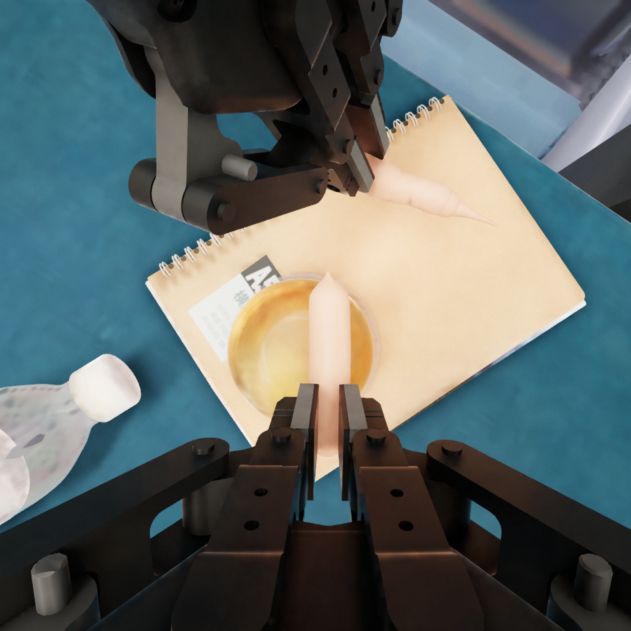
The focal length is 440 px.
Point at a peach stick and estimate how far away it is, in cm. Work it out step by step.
Position in the image: (385, 177)
Edges: (423, 211), (434, 179)
Size in pixels = sqrt((434 - 423)^2 + (211 - 179)^2) = 34 px
Physical size ≈ 1.4 cm
Depth = focal length * physical size / size in pixels = 440 * 1.4 / 34 = 18.1 cm
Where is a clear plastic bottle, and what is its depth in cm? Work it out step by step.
Position in the image: (90, 386)
Edges: (77, 405), (132, 371)
Size in pixels = sqrt((132 - 77)^2 + (405 - 371)^2) = 65 px
Physical size ≈ 3.3 cm
Depth = focal length * physical size / size in pixels = 440 * 3.3 / 65 = 22.3 cm
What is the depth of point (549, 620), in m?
0.064
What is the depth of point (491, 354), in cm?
25.8
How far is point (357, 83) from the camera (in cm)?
14.9
